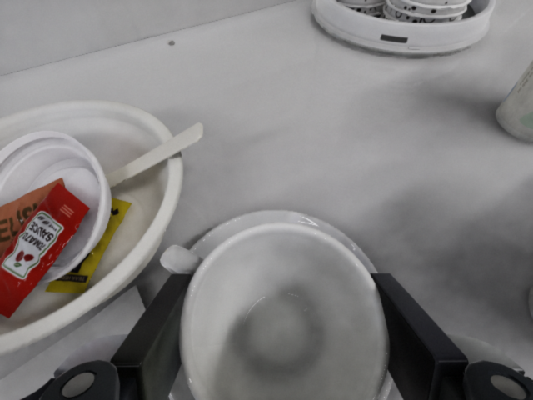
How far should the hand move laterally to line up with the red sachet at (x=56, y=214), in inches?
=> Left 4.9 inches.
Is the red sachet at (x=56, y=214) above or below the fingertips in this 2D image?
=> Above.
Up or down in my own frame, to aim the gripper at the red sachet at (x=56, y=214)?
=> Up.
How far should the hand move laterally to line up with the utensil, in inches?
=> Left 2.0 inches.
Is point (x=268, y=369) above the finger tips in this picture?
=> No.
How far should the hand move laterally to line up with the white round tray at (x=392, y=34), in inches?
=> Right 5.4 inches.
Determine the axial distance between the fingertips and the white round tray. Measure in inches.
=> About 9.2 inches.
